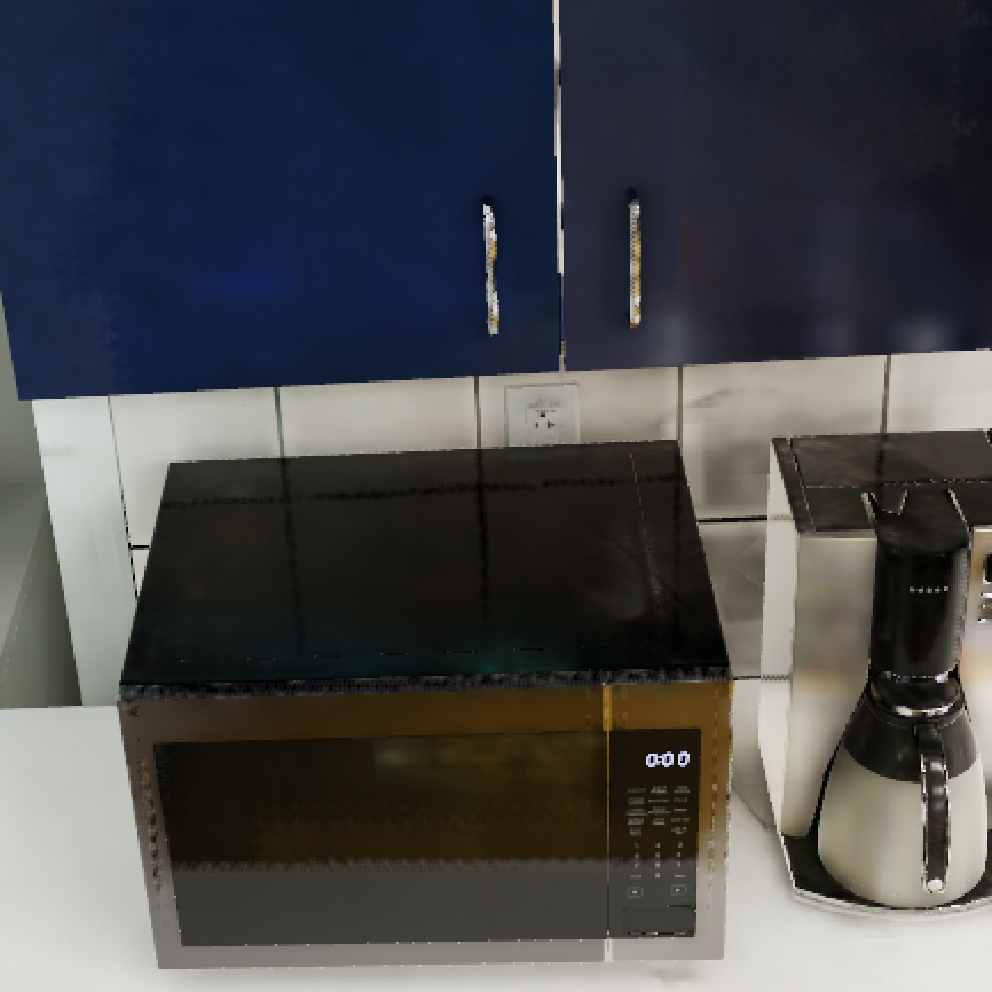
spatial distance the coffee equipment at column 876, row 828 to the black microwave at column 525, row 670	0.40 m
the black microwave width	0.51 m
